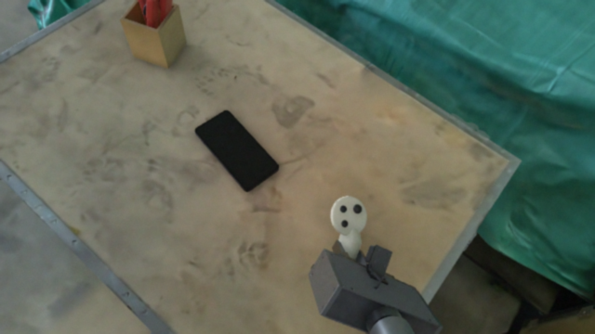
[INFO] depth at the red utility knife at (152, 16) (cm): 76
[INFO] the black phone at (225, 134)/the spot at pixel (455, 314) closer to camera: black phone at (225, 134)
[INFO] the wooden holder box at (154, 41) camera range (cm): 80
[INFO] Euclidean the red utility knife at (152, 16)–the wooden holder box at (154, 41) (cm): 5
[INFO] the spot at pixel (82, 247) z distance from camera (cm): 68
